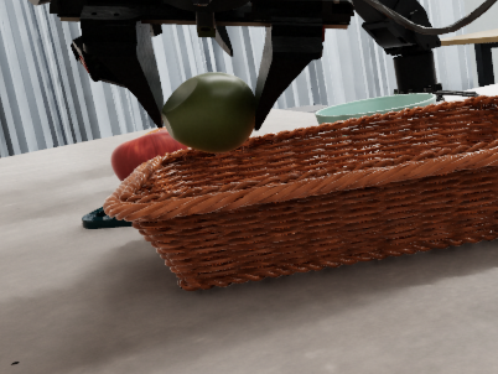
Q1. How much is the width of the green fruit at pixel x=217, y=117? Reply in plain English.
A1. Around 59mm, I'd say.

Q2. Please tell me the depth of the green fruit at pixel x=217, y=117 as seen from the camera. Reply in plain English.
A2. 431mm or so.

